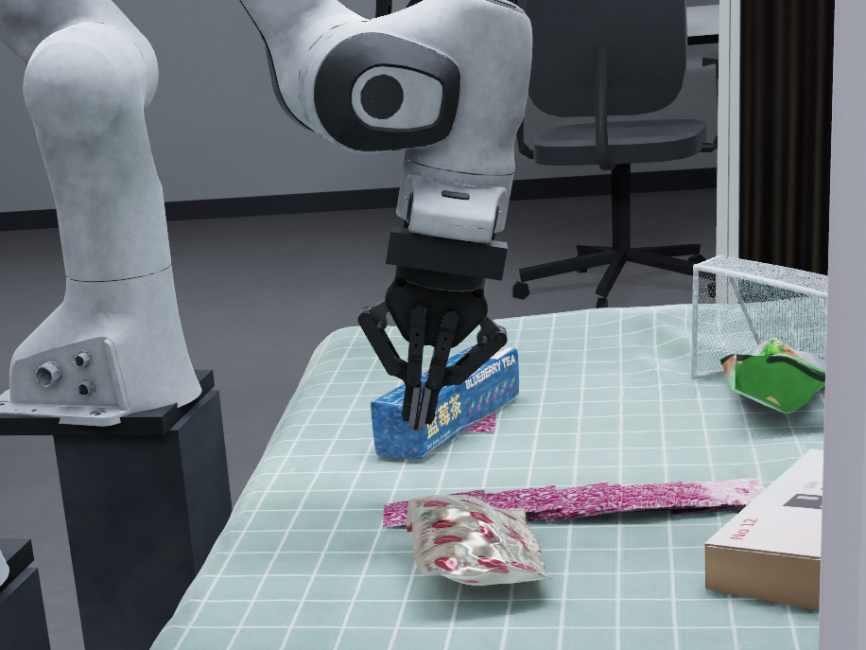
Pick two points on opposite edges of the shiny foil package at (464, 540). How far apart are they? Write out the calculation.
Real span: about 9.4 cm
Edges: (413, 540), (536, 540)
Apparent span = 536 - 413 = 123 px
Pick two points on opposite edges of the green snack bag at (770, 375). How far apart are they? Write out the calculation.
Real span: about 6.0 cm
Edges: (759, 402), (784, 343)
Apparent span = sqrt((784 - 759)^2 + (402 - 343)^2) = 64 px
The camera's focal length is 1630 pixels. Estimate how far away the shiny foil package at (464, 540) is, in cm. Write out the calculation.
Depth = focal length * real span / apparent span = 1630 * 9.4 / 123 = 124.6 cm
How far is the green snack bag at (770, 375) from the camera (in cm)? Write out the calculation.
Depth = focal length * real span / apparent span = 1630 * 6.0 / 64 = 152.8 cm
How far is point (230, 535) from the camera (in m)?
1.366
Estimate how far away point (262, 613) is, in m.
1.208
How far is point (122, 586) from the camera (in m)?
1.754
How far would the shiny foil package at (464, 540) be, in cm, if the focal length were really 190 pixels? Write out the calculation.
Depth = focal length * real span / apparent span = 190 * 9.4 / 123 = 14.5 cm
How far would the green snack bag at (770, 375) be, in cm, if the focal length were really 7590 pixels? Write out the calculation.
Depth = focal length * real span / apparent span = 7590 * 6.0 / 64 = 711.6 cm
